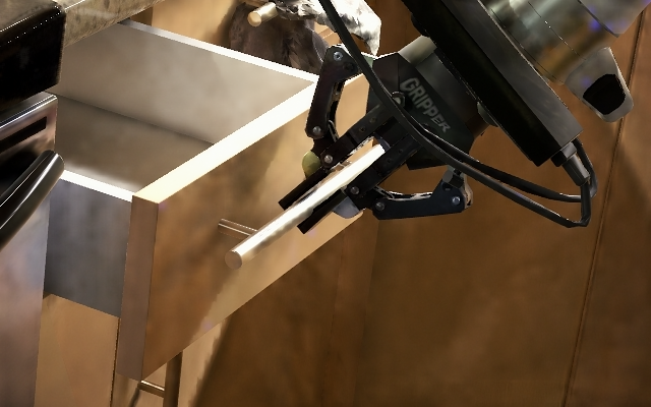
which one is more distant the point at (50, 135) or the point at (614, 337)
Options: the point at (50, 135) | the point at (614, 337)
the point at (614, 337)
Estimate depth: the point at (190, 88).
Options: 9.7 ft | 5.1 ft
5.1 ft
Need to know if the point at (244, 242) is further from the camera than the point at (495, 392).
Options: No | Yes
No
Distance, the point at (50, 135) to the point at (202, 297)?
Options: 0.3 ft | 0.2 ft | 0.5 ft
0.5 ft
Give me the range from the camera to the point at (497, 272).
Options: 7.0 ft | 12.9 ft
7.0 ft
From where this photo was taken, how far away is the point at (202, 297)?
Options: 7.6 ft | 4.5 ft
4.5 ft
